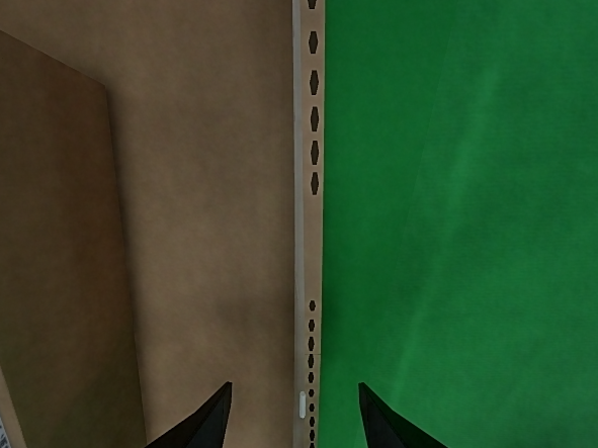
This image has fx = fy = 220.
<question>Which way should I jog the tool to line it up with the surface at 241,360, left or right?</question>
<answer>Left for the surface at 241,360.</answer>
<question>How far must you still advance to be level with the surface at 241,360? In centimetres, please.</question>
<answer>Estimated 1.9 cm.</answer>
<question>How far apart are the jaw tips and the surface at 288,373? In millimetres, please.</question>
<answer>Roughly 25 mm.</answer>
